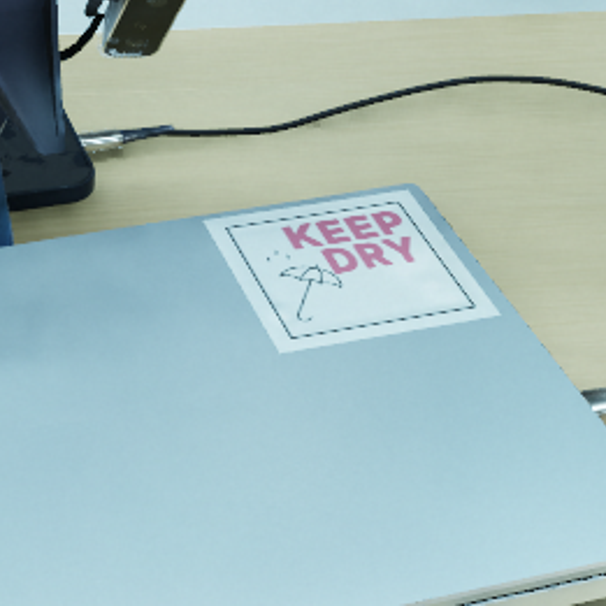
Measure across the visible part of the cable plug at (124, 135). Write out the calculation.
Real size: about 4.3 cm
Edge pixels: (81, 142), (173, 129)
Size in pixels = sqrt((173 - 81)^2 + (142 - 129)^2) = 93 px
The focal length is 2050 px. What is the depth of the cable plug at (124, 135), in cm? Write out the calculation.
Depth = focal length * real size / size in pixels = 2050 * 4.3 / 93 = 94.8 cm
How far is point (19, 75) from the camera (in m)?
0.749
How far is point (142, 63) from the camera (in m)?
0.982
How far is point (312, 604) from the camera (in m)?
0.651
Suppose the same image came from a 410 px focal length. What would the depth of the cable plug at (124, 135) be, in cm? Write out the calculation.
Depth = focal length * real size / size in pixels = 410 * 4.3 / 93 = 19.0 cm
